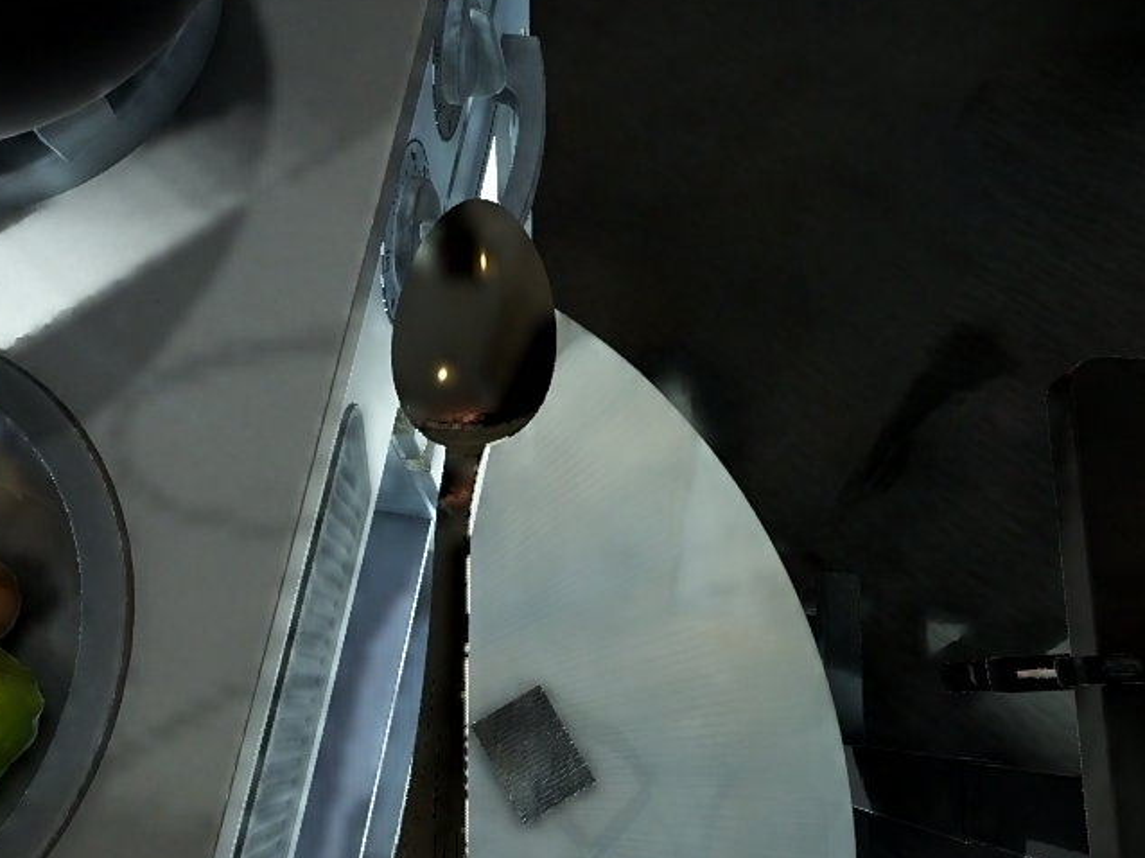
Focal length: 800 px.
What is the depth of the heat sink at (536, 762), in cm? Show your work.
Real size ≈ 7.9 cm
Endpoints: (503, 705), (560, 802)
Apparent size = √((560 − 503)² + (802 − 705)²) = 113 px
Distance = focal length × real size ÷ apparent size = 800 × 7.9 ÷ 113 = 55.9 cm
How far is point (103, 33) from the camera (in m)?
0.153
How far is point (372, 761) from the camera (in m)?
0.429
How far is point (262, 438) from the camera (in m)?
0.195
